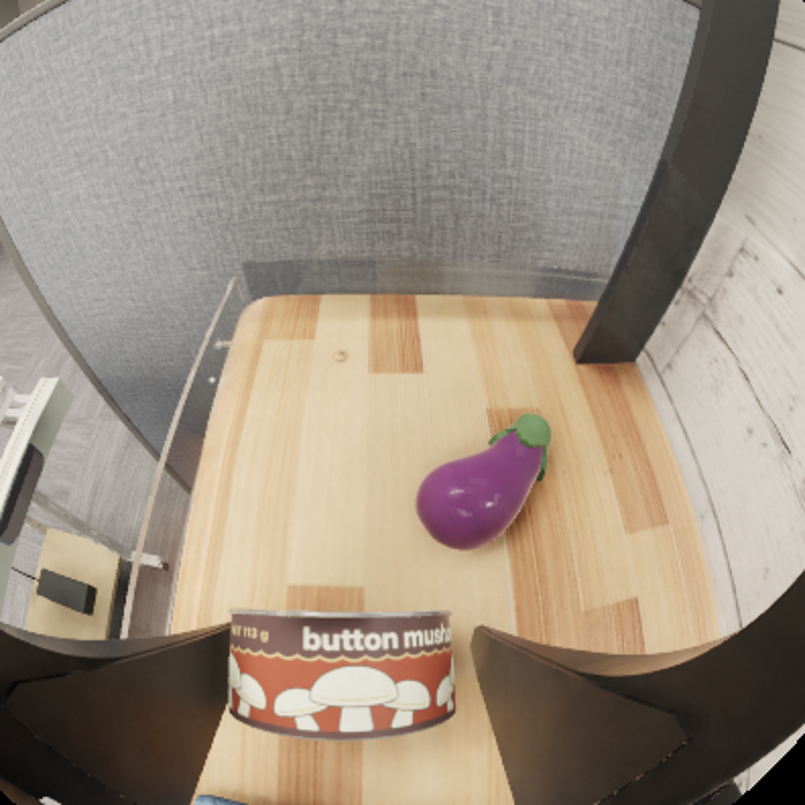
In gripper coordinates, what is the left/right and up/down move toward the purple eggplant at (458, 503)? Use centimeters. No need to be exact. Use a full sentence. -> The gripper should go 4 cm to the right and 2 cm up.
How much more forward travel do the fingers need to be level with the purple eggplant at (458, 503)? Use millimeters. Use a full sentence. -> The axial distance from the jaws to the purple eggplant at (458, 503) is 46 mm.
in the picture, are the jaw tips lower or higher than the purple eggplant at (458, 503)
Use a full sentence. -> In the picture, the jaw tips appear lower than the purple eggplant at (458, 503).
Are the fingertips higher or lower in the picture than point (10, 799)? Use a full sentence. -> The fingertips are higher in the picture.
